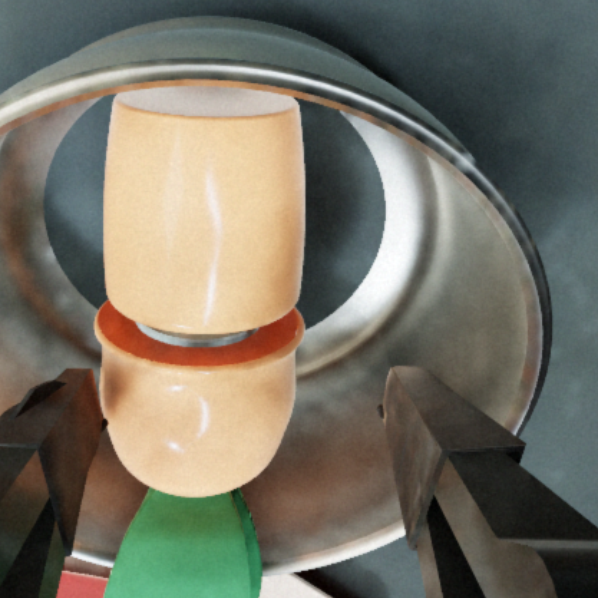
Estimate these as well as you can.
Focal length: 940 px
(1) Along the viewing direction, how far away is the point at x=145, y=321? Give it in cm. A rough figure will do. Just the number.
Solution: 16
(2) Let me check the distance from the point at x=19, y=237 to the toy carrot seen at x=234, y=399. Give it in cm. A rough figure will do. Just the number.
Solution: 7
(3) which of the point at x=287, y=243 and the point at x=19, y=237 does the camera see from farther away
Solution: point at x=19, y=237
